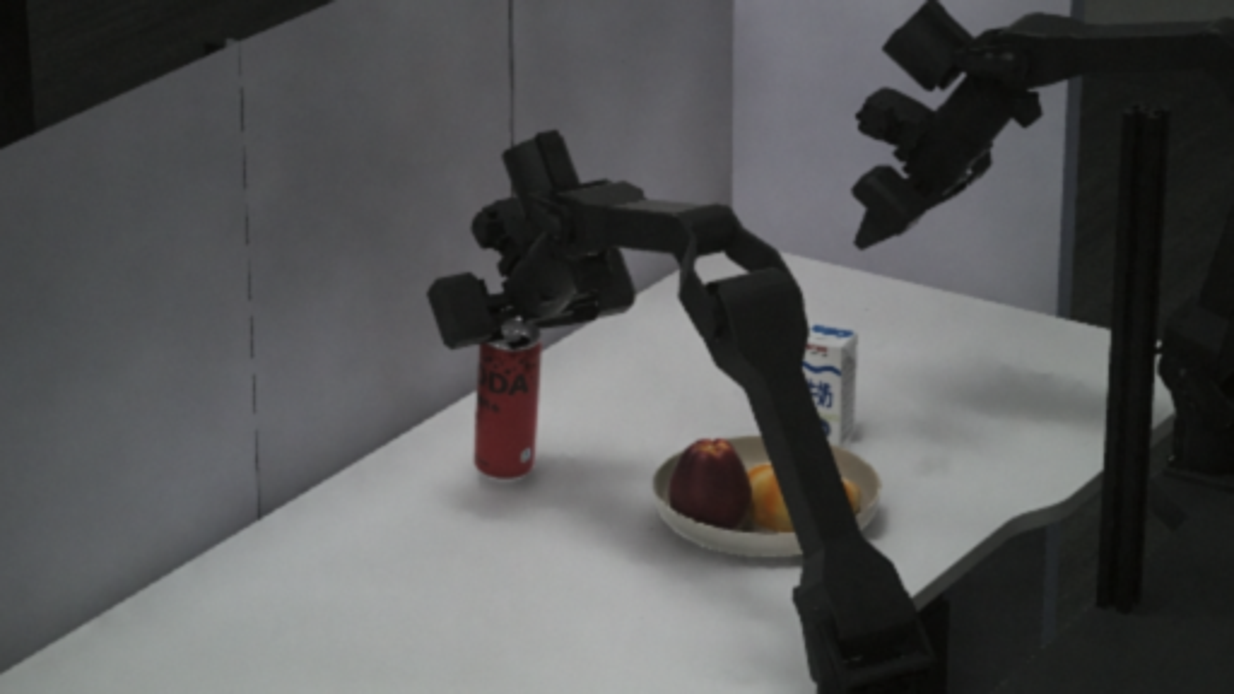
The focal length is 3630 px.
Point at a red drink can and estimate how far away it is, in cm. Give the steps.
Position in the image: (502, 393)
Endpoints: (477, 398), (539, 401)
Span in pixels = sqrt((539 - 477)**2 + (401 - 398)**2) = 62 px
Real span ~ 5.7 cm
Depth = focal length * real span / span in pixels = 3630 * 5.7 / 62 = 333.7 cm
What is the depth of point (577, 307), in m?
3.275
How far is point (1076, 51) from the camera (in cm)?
322.5
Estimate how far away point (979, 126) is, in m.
3.292
